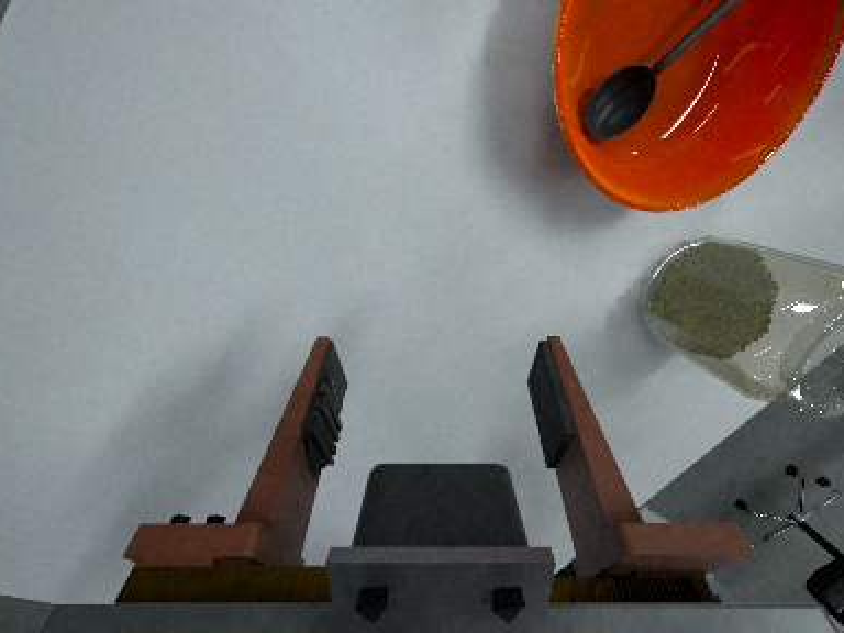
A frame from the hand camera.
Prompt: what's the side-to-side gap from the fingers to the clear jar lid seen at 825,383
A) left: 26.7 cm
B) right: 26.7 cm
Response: B

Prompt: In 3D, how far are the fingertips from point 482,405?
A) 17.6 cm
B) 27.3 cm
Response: B

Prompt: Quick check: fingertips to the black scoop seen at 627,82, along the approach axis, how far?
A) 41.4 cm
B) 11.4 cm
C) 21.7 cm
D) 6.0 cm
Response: C

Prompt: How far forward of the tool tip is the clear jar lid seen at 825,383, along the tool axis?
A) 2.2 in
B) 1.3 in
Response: A

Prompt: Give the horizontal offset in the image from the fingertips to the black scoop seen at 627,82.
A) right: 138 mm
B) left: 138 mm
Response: A

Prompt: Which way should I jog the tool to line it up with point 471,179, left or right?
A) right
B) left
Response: A

